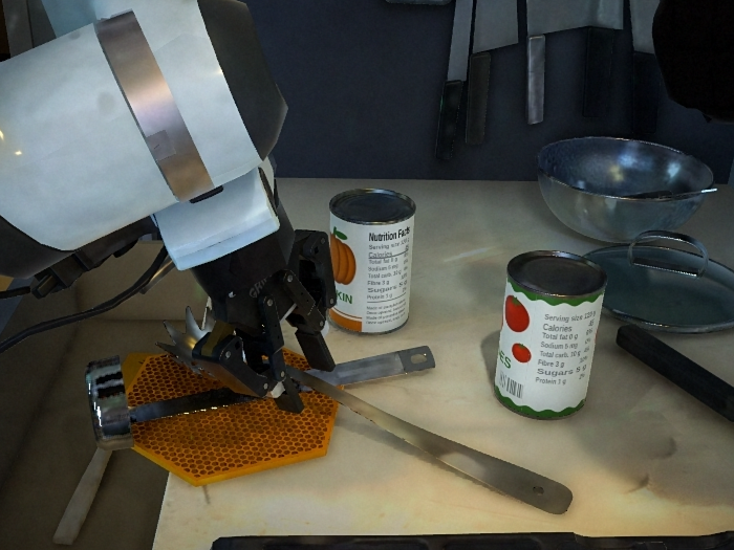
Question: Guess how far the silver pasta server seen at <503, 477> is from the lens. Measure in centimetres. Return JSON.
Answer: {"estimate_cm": 64.4}

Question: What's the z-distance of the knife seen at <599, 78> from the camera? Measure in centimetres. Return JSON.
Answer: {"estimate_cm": 109.3}

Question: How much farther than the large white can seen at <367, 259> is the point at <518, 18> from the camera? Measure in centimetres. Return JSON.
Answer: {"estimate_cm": 28.7}

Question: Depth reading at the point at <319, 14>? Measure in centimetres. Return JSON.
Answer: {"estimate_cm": 106.4}

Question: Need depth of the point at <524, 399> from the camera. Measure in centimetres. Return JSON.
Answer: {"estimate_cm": 71.5}

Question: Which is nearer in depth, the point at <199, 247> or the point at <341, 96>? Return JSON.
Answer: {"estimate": "point at <199, 247>"}

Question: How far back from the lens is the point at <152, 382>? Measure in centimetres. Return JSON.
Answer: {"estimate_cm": 73.6}

